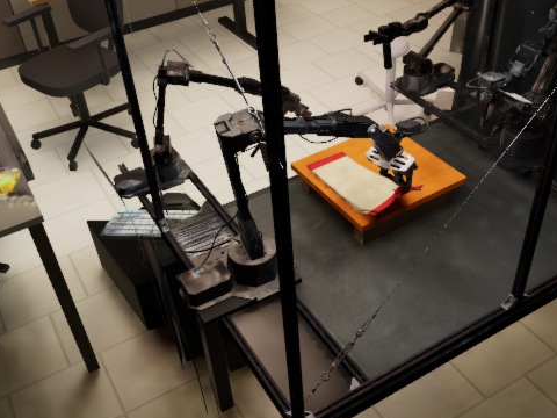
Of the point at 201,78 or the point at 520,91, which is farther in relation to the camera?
the point at 520,91

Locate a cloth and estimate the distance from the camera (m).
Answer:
(354, 179), 1.770 m

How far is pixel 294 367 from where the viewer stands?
115.4 centimetres

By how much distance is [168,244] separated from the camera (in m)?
1.77

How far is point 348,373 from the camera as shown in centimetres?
139.6

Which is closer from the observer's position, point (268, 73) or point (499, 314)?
point (268, 73)

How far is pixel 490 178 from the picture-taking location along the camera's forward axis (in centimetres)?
189.7

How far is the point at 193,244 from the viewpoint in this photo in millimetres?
1759

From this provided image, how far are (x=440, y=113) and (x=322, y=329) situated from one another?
3.337ft

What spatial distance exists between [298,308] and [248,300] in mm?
124

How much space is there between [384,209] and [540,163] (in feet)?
1.95

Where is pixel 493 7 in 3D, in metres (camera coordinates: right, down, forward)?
(0.681, -0.637, 1.999)

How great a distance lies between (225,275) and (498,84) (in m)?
0.83

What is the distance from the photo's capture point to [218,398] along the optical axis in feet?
7.08

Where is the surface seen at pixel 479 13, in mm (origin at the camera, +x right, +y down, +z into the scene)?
(708, -688, 2222)

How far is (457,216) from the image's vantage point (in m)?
1.77

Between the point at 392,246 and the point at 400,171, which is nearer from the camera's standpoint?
the point at 400,171

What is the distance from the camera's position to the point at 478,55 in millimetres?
2200
